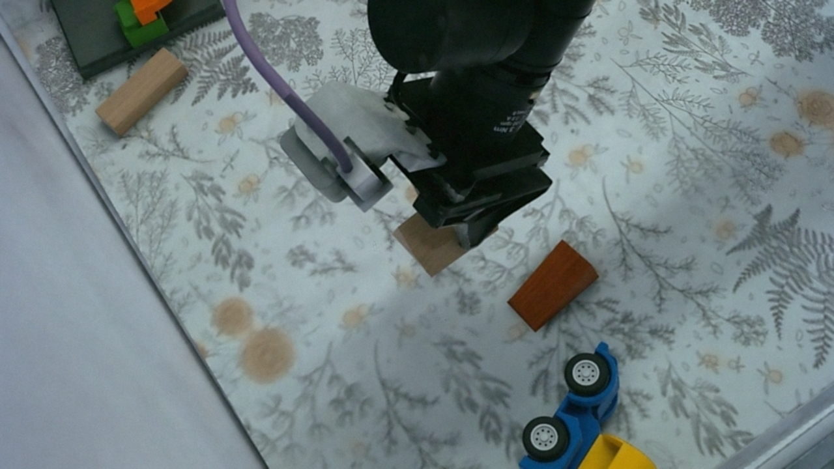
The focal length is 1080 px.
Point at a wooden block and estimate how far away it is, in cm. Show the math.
Location: (129, 106)
Endpoints: (106, 124), (177, 59)
Apparent span = √((177 − 106)² + (124 − 59)²) = 96 px
Real span ≈ 7.6 cm
Depth = focal length × real span ÷ apparent span = 1080 × 7.6 ÷ 96 = 85.5 cm
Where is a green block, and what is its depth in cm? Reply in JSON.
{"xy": [141, 32], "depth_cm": 86.0}
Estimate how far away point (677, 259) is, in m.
0.75
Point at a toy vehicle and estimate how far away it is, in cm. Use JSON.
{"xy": [583, 379], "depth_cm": 67.0}
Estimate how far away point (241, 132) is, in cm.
83.8
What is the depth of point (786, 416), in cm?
69.9
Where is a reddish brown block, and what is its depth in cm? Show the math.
Location: (562, 278)
Endpoints: (519, 315), (582, 256)
Apparent span = √((582 − 519)² + (315 − 256)²) = 86 px
Real span ≈ 6.0 cm
Depth = focal length × real span ÷ apparent span = 1080 × 6.0 ÷ 86 = 75.3 cm
